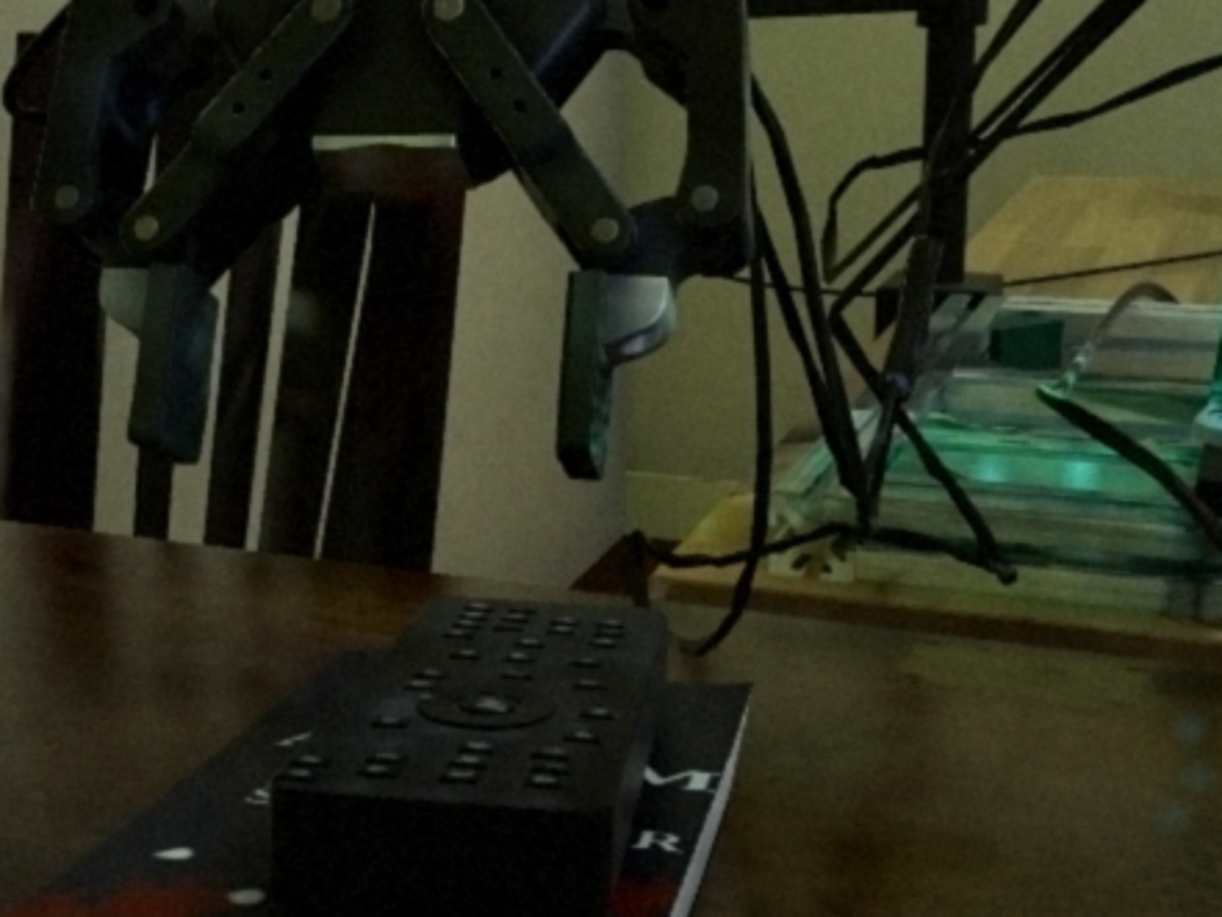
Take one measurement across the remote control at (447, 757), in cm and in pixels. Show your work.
Actual span ≈ 6.6 cm
Endpoints: (299, 745), (645, 775)
Span in pixels = √((645 − 299)² + (775 − 745)²) = 347 px
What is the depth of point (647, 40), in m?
0.332
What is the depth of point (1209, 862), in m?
0.395
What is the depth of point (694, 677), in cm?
53.3
